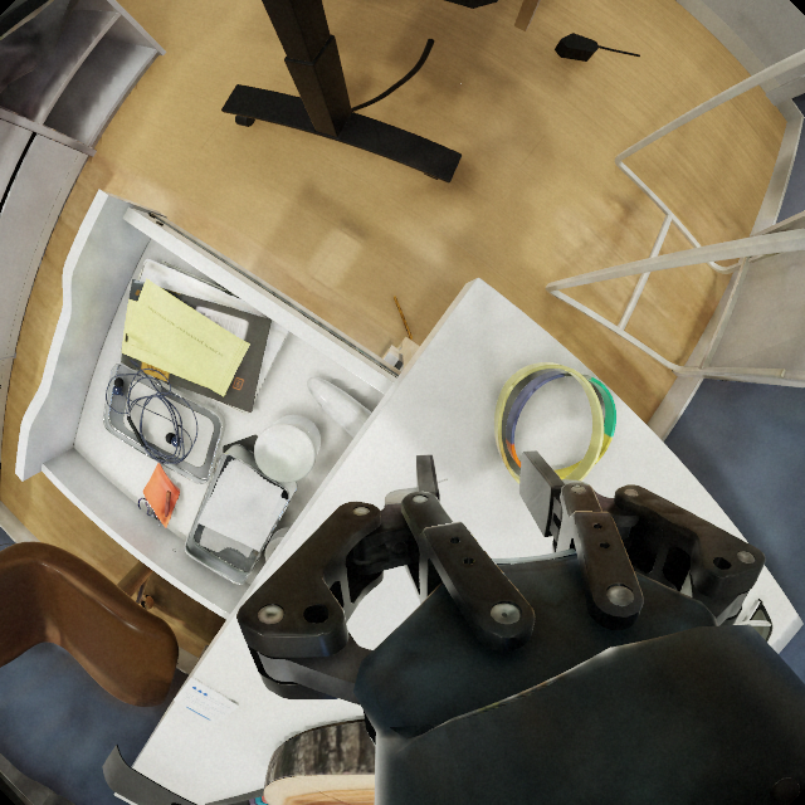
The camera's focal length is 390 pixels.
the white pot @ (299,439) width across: 6.5 centimetres
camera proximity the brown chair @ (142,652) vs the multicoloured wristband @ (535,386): the multicoloured wristband
